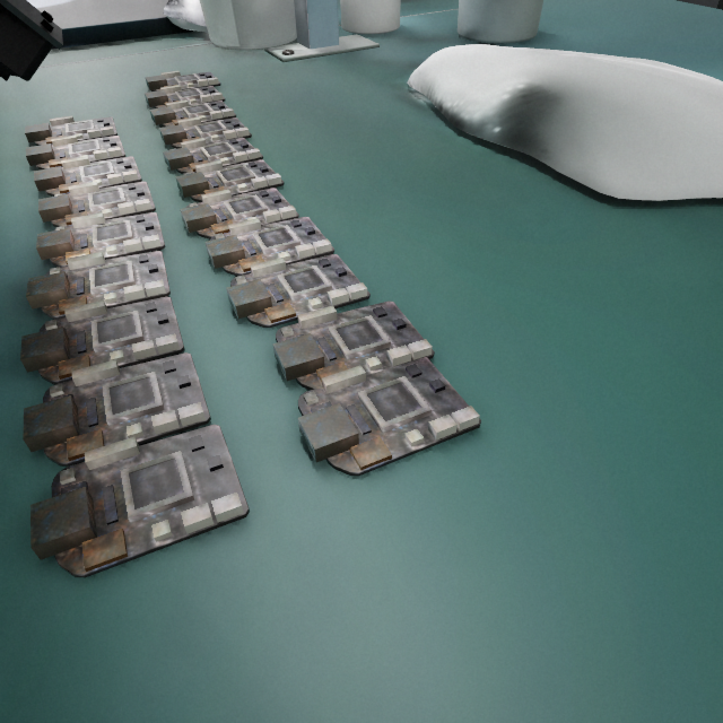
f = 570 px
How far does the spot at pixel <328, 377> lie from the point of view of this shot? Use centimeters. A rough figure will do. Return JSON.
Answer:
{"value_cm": 20}
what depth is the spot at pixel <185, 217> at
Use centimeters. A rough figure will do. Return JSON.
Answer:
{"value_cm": 28}
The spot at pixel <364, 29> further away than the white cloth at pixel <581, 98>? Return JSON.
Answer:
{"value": true}
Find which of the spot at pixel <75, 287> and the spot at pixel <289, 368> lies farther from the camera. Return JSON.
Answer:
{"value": "spot at pixel <75, 287>"}
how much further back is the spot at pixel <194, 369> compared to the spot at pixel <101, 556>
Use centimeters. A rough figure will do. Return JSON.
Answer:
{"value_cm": 6}
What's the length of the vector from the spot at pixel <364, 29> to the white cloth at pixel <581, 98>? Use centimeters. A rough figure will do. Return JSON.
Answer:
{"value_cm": 33}
